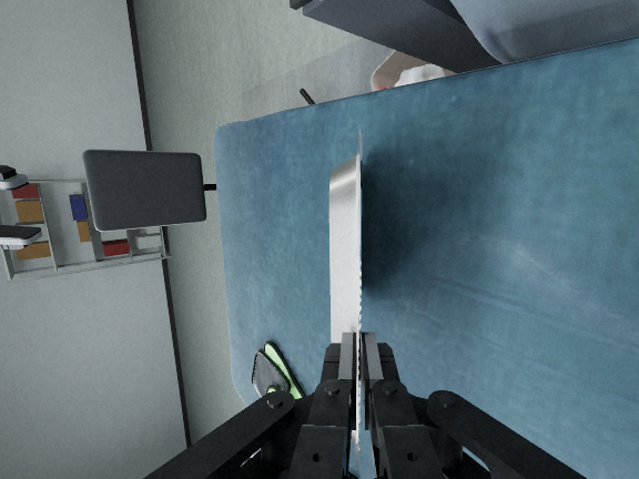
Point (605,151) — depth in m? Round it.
0.19
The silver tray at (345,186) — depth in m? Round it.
0.14
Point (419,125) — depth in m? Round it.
0.30
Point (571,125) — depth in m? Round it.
0.20
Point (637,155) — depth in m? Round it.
0.17
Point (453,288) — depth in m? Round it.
0.29
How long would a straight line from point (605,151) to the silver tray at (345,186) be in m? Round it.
0.18
